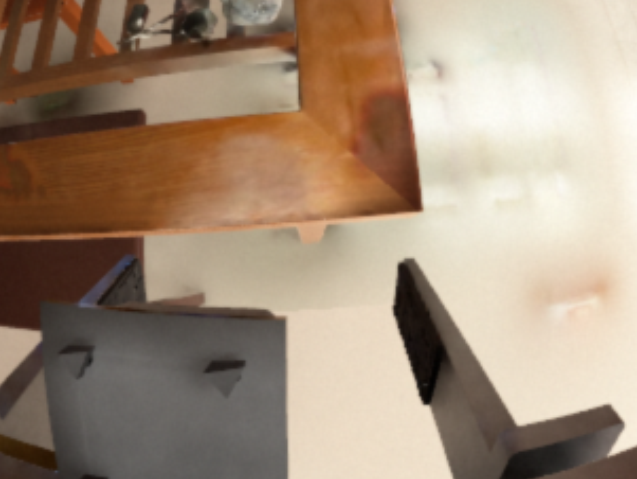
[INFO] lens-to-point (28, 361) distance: 8.7 cm
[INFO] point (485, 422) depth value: 7.8 cm
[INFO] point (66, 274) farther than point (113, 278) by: 48.5 cm
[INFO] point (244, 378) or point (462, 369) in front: point (244, 378)
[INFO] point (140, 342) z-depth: 3.9 cm
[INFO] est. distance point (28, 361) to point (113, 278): 4.8 cm
